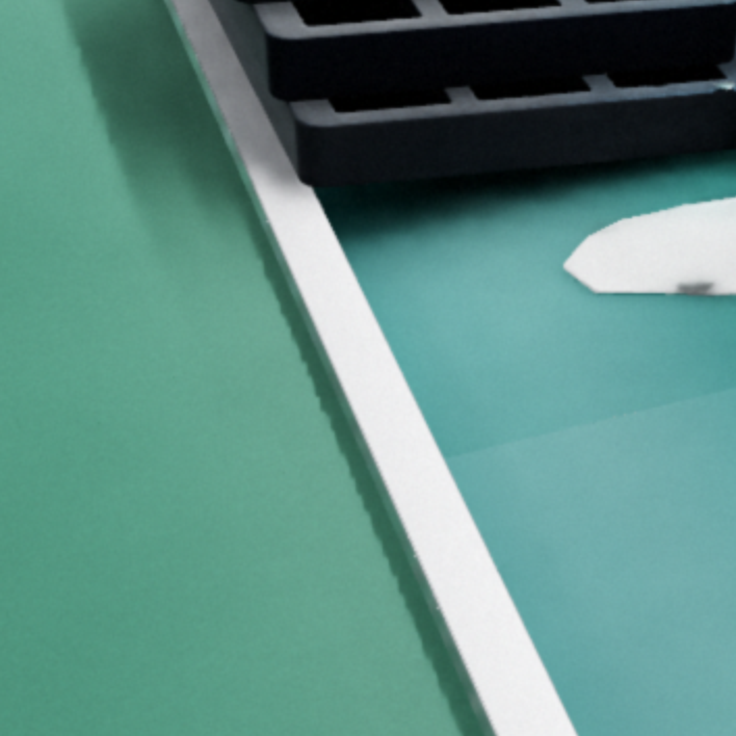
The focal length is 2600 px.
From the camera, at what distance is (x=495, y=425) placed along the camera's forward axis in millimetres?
1249

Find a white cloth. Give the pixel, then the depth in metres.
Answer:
(653,265), 1.348 metres

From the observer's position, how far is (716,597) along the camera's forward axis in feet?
3.65

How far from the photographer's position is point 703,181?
4.682 ft

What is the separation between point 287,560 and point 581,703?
0.15m

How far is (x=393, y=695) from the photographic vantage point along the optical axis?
105.4cm

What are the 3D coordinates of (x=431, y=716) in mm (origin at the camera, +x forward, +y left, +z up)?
(1039, -25, -140)

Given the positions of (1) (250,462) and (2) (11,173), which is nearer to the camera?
(1) (250,462)

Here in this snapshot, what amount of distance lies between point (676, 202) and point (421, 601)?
0.39 meters

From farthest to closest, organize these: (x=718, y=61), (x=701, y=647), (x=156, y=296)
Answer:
(x=718, y=61) > (x=156, y=296) > (x=701, y=647)

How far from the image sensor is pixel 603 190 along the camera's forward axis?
4.705 ft

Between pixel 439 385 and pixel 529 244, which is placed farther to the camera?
pixel 529 244

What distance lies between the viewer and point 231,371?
1285 millimetres

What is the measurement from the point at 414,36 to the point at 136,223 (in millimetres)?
185

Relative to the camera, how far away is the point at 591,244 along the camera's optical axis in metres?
1.37

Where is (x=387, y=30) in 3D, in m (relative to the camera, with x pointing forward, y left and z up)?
(1.389, -0.011, 0.180)

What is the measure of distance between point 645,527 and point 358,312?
0.20 metres

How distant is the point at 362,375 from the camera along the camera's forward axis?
4.038ft
